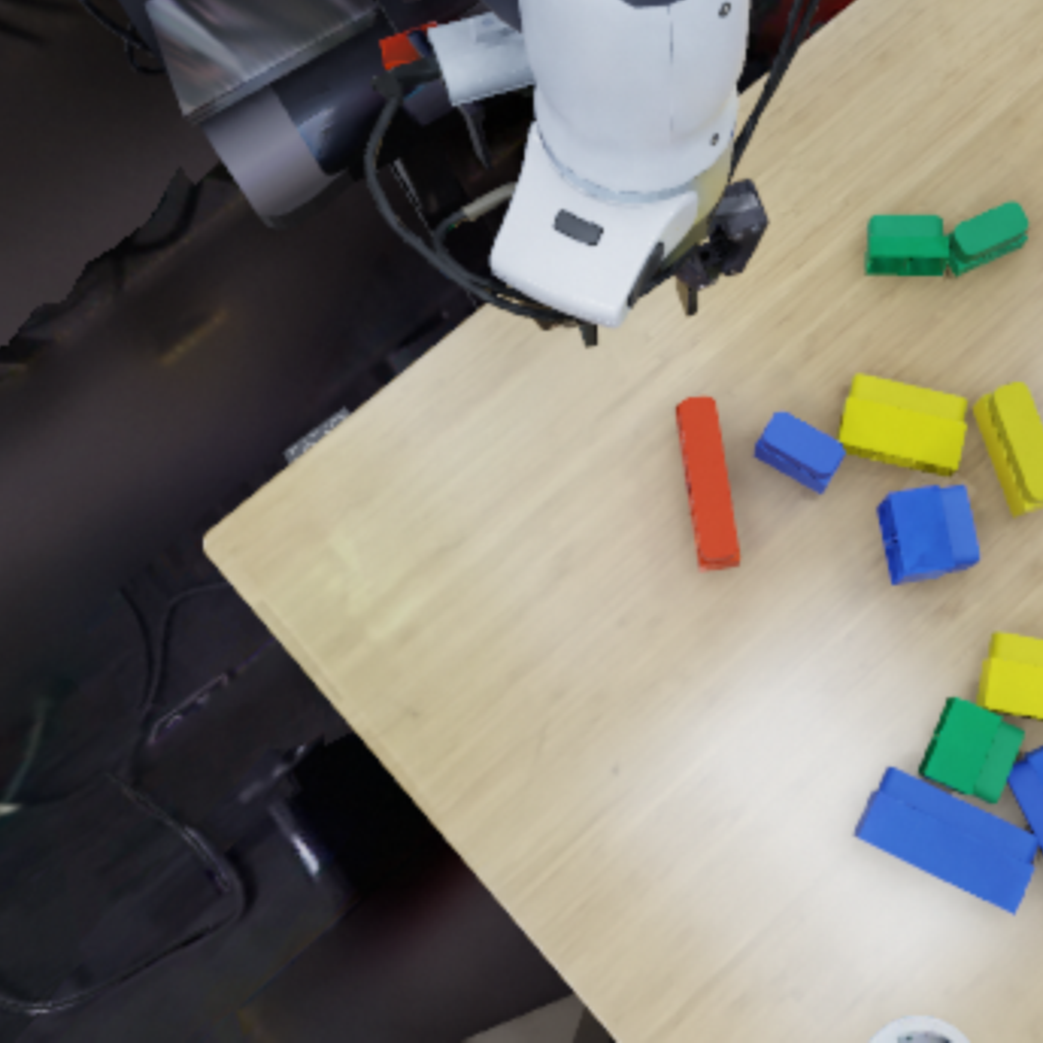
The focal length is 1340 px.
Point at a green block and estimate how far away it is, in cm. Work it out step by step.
Pixel: (980, 765)
Endpoints: (955, 791), (988, 712)
Size in the image = √((988 − 955)² + (791 − 712)²) = 86 px
True size ≈ 6.3 cm
Depth = focal length × true size / size in the image = 1340 × 6.3 / 86 = 98.2 cm
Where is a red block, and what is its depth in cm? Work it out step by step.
Pixel: (704, 474)
Endpoints: (694, 397), (720, 569)
Size in the image = √((720 − 694)² + (569 − 397)²) = 174 px
True size ≈ 13.1 cm
Depth = focal length × true size / size in the image = 1340 × 13.1 / 174 = 100.9 cm
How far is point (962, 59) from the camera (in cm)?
112.8
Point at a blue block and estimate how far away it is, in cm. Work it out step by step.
Pixel: (935, 823)
Endpoints: (867, 797), (1030, 878)
Size in the image = √((1030 − 867)² + (878 − 797)²) = 182 px
True size ≈ 13.0 cm
Depth = focal length × true size / size in the image = 1340 × 13.0 / 182 = 95.7 cm
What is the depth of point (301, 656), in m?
1.02
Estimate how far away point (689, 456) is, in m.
1.00
